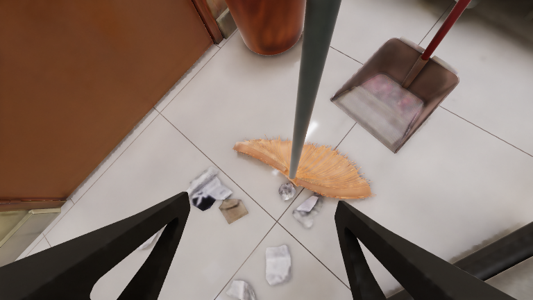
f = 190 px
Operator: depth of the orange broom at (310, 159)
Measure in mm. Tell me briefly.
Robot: From the lens, the orange broom at (310, 159) is about 580 millimeters away.
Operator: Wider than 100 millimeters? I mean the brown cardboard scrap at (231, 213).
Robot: No.
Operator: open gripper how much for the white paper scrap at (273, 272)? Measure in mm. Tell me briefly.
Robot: The white paper scrap at (273, 272) is roughly 70 millimeters across.
